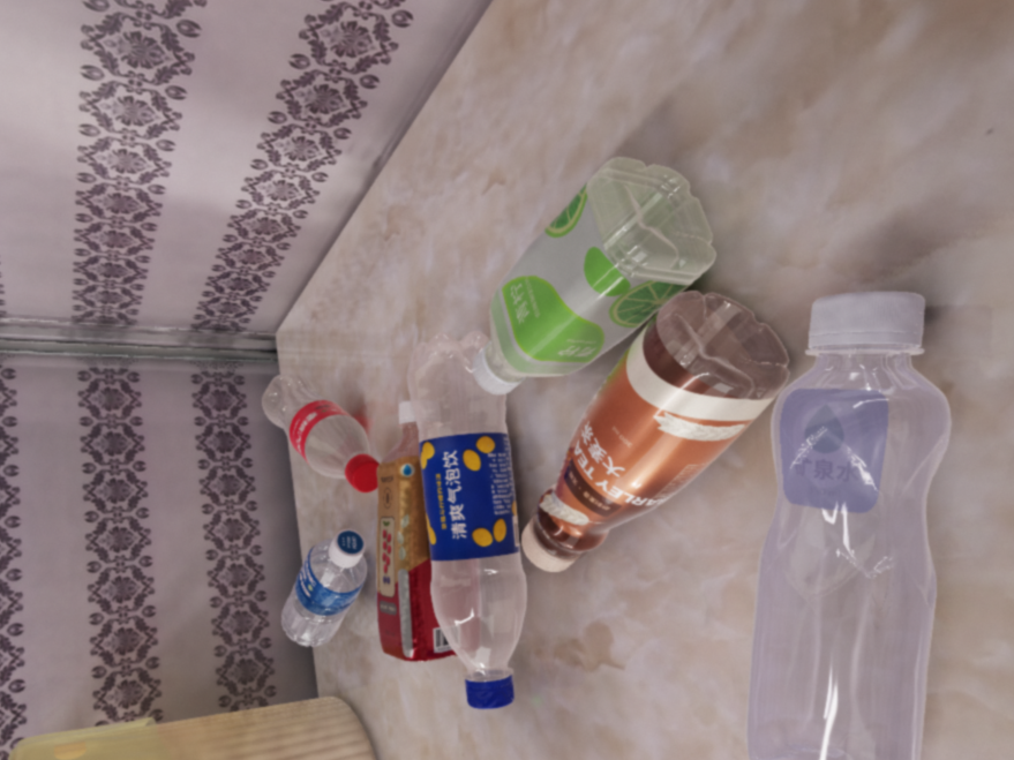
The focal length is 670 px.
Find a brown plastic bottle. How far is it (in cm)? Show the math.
Pixel: (646, 409)
Endpoints: (599, 387), (695, 477)
Size in pixels = sqrt((695 - 599)^2 + (477 - 387)^2) = 132 px
Actual size ≈ 5.6 cm
Distance from the camera = focal length * actual size / size in pixels = 670 * 5.6 / 132 = 28.4 cm
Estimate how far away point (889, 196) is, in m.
0.242
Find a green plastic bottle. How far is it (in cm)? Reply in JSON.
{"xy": [551, 286], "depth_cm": 31.6}
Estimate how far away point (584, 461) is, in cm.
30.4
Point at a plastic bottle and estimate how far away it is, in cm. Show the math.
Pixel: (468, 489)
Endpoints: (450, 334), (490, 688)
Size in pixels = sqrt((490 - 450)^2 + (688 - 334)^2) = 356 px
Actual size ≈ 22.2 cm
Distance from the camera = focal length * actual size / size in pixels = 670 * 22.2 / 356 = 41.8 cm
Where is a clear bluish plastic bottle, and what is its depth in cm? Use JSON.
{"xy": [824, 654], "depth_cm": 21.6}
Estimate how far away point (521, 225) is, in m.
0.427
